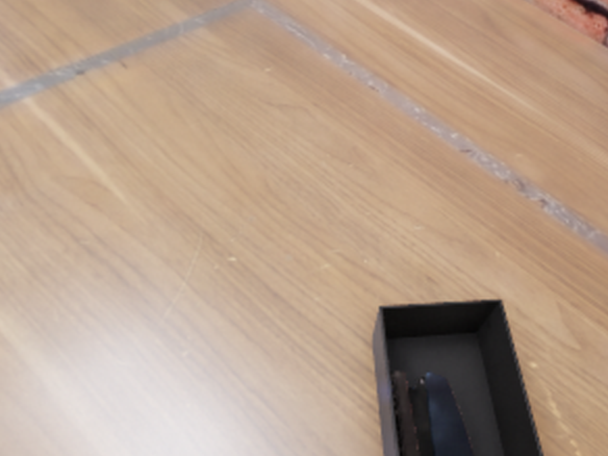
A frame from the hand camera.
Going straight from the surface at (26, 9) to the surface at (552, 344) covers 56.8cm.
Going straight from the surface at (434, 232) to the surface at (421, 57) covers 22.7cm.
Going straight from the surface at (153, 73) to the surface at (155, 421) covers 31.5cm.
The surface at (26, 9) is at a depth of 51.8cm.
